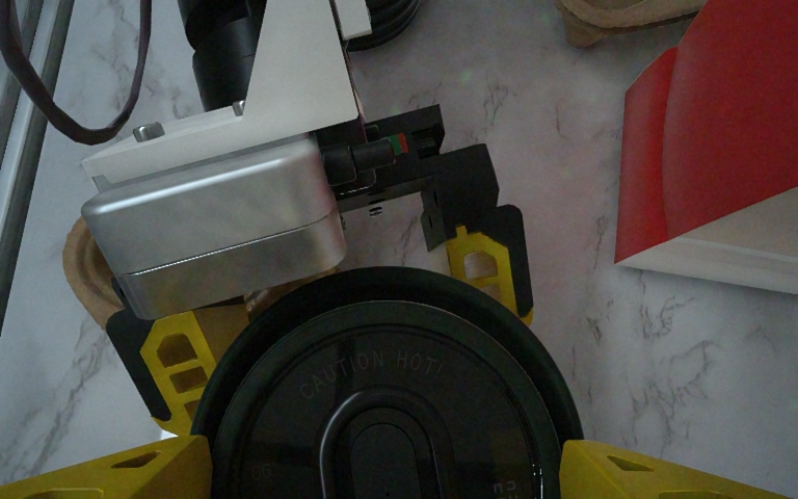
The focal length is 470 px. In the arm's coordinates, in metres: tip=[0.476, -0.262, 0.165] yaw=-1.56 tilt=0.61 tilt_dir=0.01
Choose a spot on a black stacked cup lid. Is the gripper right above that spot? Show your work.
Black stacked cup lid: at (351, 48)
Spot straight below the gripper: (393, 393)
Gap right in the picture ≈ -0.026 m
Gap up in the picture ≈ 0.197 m
Picture right, in the arm's axes = (cos(yaw), sin(yaw)) = (cos(-1.56), sin(-1.56)) = (0.011, -1.000)
Picture up, in the arm's axes = (-sin(yaw), cos(yaw)) = (1.000, 0.011)
Move = gap right * picture right + gap up * picture up = -0.026 * (0.011, -1.000) + 0.197 * (1.000, 0.011) = (0.197, 0.028) m
New position = tip + move = (0.476, -0.262) + (0.197, 0.028) = (0.673, -0.234) m
Distance to move = sqrt(0.197^2 + 0.028^2) = 0.199 m
Lined up (within 0.02 m)? 0.199 >= 0.02, so no
